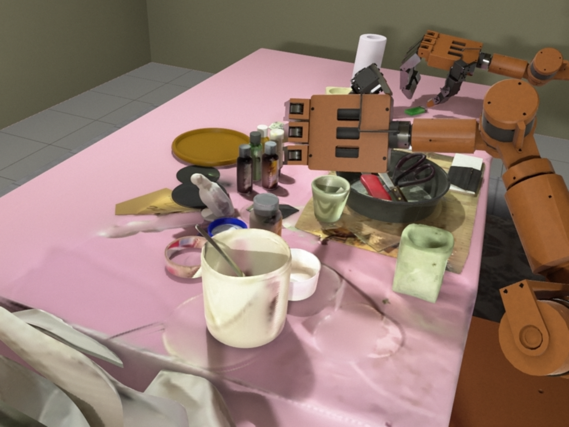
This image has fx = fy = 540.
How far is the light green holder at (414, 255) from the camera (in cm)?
88.5
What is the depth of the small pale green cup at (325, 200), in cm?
106.9
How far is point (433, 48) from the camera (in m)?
1.470
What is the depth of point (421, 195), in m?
1.162
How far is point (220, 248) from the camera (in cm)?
77.4
